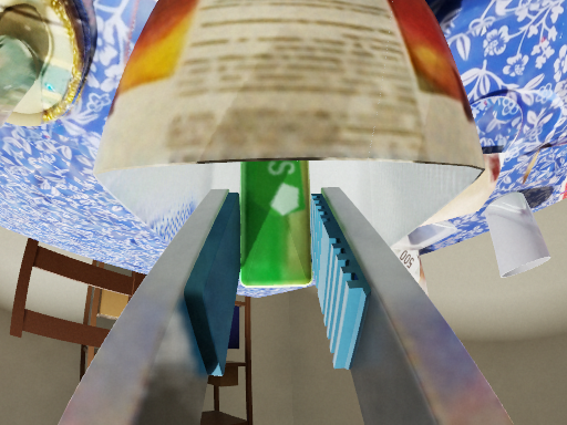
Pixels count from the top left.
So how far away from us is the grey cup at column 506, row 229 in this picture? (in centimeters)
24.4 cm.
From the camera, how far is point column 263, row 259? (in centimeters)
7.9 cm.
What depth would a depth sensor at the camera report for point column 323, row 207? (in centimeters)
6.9 cm.
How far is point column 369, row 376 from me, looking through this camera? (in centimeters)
3.5 cm.
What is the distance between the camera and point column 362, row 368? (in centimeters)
3.9 cm.
